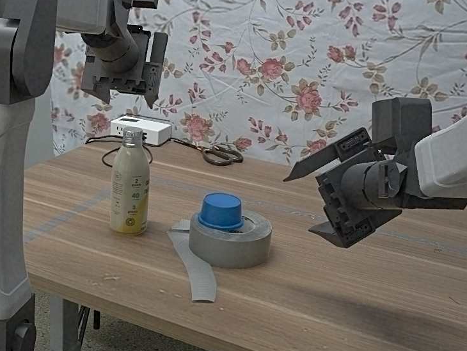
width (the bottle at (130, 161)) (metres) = 0.064
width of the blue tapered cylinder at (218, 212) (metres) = 0.065
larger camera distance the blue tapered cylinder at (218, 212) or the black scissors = black scissors
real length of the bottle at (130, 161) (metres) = 0.152
